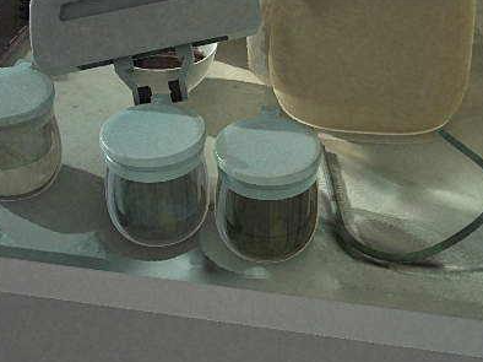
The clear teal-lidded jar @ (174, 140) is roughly 82 mm across.
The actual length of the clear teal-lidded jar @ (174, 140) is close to 121 mm.
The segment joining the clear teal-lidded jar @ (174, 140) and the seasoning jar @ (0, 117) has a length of 150 mm.
